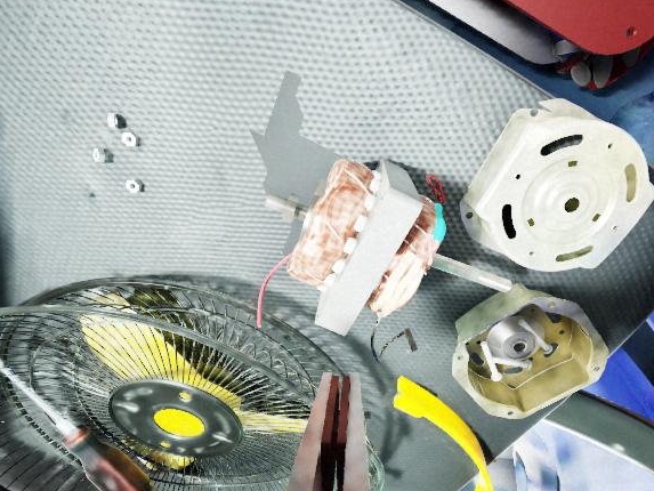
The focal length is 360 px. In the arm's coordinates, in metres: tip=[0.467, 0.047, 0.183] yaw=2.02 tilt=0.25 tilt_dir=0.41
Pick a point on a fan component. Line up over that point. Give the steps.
Fan component: at (218, 417)
Where the gripper would land: (351, 274)
Offset right in the picture ≈ -0.102 m
Offset up in the picture ≈ -0.108 m
Picture right, in the arm's axes = (cos(yaw), sin(yaw)) = (cos(2.02), sin(2.02)) = (-0.434, 0.901)
Picture up, in the arm's axes = (-sin(yaw), cos(yaw)) = (-0.901, -0.434)
Move = offset right × picture right + offset up × picture up = -0.102 × (-0.434, 0.901) + (-0.108) × (-0.901, -0.434) = (0.142, -0.045) m
Target = tip + move = (0.467, 0.047) + (0.142, -0.045) = (0.609, 0.002) m
Length of the move = √(0.142² + (-0.045)²) = 0.149 m
Lined up already (within 0.02 m)? 0.149 ≥ 0.02, so no
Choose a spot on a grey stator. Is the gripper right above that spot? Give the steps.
Grey stator: at (384, 226)
Where the gripper would land: (351, 274)
Offset right in the picture ≈ 0.018 m
Offset up in the picture ≈ 0.065 m
Picture right, in the arm's axes = (cos(yaw), sin(yaw)) = (cos(2.02), sin(2.02)) = (-0.434, 0.901)
Picture up, in the arm's axes = (-sin(yaw), cos(yaw)) = (-0.901, -0.434)
Move = offset right × picture right + offset up × picture up = 0.018 × (-0.434, 0.901) + 0.065 × (-0.901, -0.434) = (-0.066, -0.012) m
Target = tip + move = (0.467, 0.047) + (-0.066, -0.012) = (0.401, 0.035) m
Length of the move = √((-0.066)² + (-0.012)²) = 0.067 m
Lined up (within 0.02 m)? 0.067 ≥ 0.02, so no
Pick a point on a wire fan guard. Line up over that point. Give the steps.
Wire fan guard: at (190, 290)
Where the gripper would land: (351, 274)
Offset right in the picture ≈ -0.091 m
Offset up in the picture ≈ 0.014 m (as if seen from straight overhead; perspective puts the point's pixel below the landing spot)
Picture right, in the arm's axes = (cos(yaw), sin(yaw)) = (cos(2.02), sin(2.02)) = (-0.434, 0.901)
Picture up, in the arm's axes = (-sin(yaw), cos(yaw)) = (-0.901, -0.434)
Move = offset right × picture right + offset up × picture up = -0.091 × (-0.434, 0.901) + 0.014 × (-0.901, -0.434) = (0.027, -0.088) m
Target = tip + move = (0.467, 0.047) + (0.027, -0.088) = (0.494, -0.041) m
Length of the move = √(0.027² + (-0.088)²) = 0.092 m
Lined up already (within 0.02 m)? 0.092 ≥ 0.02, so no
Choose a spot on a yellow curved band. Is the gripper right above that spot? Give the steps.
Yellow curved band: at (411, 403)
Where the gripper would land: (351, 274)
Offset right in the picture ≈ 0.046 m
Offset up in the picture ≈ -0.100 m
Picture right, in the arm's axes = (cos(yaw), sin(yaw)) = (cos(2.02), sin(2.02)) = (-0.434, 0.901)
Picture up, in the arm's axes = (-sin(yaw), cos(yaw)) = (-0.901, -0.434)
Move = offset right × picture right + offset up × picture up = 0.046 × (-0.434, 0.901) + (-0.100) × (-0.901, -0.434) = (0.070, 0.085) m
Target = tip + move = (0.467, 0.047) + (0.070, 0.085) = (0.537, 0.132) m
Length of the move = √(0.070² + 0.085²) = 0.110 m
Lined up (within 0.02 m)? 0.110 ≥ 0.02, so no
